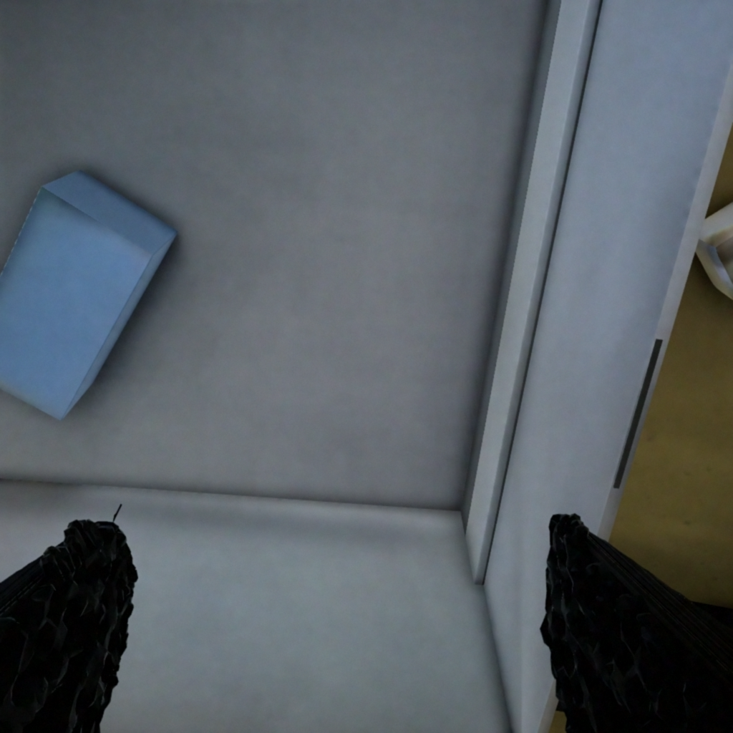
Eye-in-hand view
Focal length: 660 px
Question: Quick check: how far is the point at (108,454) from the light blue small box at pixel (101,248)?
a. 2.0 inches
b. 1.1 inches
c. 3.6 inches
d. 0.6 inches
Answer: c

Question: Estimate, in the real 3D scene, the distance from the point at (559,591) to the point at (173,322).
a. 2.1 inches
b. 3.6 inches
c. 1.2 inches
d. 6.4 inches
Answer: d

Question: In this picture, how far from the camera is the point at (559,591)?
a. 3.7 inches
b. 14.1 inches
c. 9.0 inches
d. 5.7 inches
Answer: a

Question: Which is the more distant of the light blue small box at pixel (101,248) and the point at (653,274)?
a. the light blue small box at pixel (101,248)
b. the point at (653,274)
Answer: a

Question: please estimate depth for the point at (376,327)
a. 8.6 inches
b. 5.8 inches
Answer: a

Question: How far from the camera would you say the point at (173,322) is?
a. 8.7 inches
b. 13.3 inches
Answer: a

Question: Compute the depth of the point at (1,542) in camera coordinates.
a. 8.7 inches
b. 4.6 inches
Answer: a

